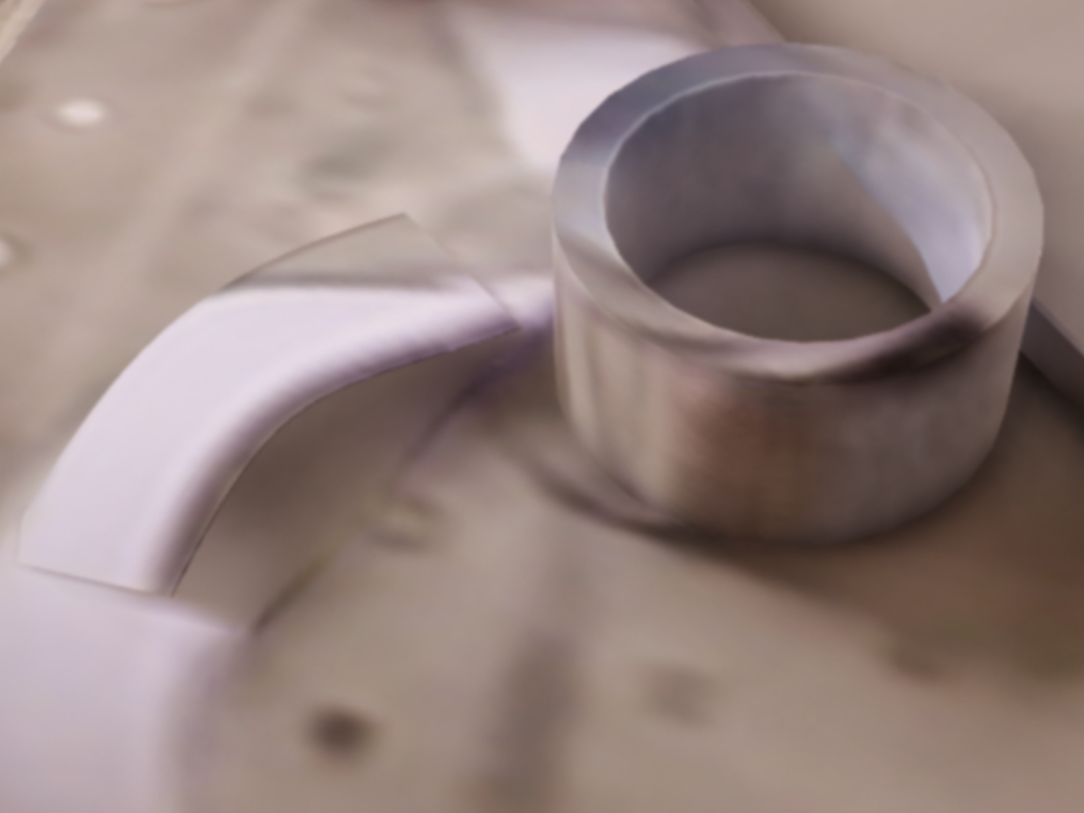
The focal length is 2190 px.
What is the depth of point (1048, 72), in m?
0.500
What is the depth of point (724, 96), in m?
0.452
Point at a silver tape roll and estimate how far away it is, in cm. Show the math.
Position in the image: (772, 177)
Endpoints: (797, 42), (797, 545)
Span in the image = 545 − 42 = 503 px
Physical span ≈ 10.7 cm
Distance = focal length × physical span ÷ span in the image = 2190 × 10.7 ÷ 503 = 46.6 cm
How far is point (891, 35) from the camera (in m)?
0.508
